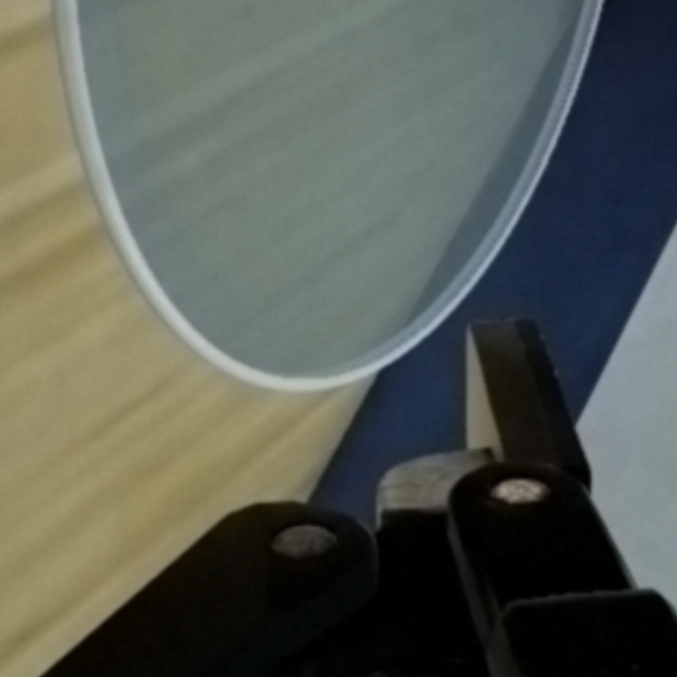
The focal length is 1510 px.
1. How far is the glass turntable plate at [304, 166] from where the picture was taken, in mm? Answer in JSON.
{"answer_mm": 367}
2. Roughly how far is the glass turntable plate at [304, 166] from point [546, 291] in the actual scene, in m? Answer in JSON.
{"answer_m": 0.112}
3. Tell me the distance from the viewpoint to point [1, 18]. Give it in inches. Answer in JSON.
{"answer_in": 11.5}
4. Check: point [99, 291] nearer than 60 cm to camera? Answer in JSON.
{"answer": true}
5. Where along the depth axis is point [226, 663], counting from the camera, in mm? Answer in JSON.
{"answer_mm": 105}
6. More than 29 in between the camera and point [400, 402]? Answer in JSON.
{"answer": false}
